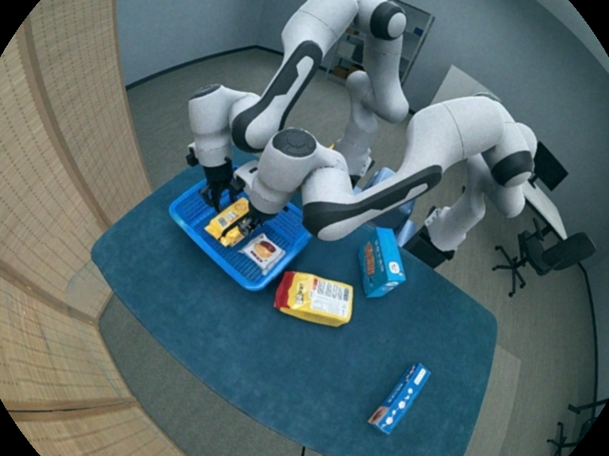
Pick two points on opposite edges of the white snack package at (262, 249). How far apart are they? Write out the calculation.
True size ≈ 7.7 cm
Edge pixels: (253, 261), (271, 241)
Size in pixels = √((271 − 253)² + (261 − 241)²) = 27 px
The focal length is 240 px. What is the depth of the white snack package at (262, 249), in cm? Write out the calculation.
Distance = focal length × true size ÷ size in pixels = 240 × 7.7 ÷ 27 = 68.4 cm
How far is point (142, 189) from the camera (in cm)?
134.6
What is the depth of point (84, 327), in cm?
83.3
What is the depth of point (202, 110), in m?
0.413
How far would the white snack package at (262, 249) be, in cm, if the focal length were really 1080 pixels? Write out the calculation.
Distance = focal length × true size ÷ size in pixels = 1080 × 7.7 ÷ 27 = 308.0 cm
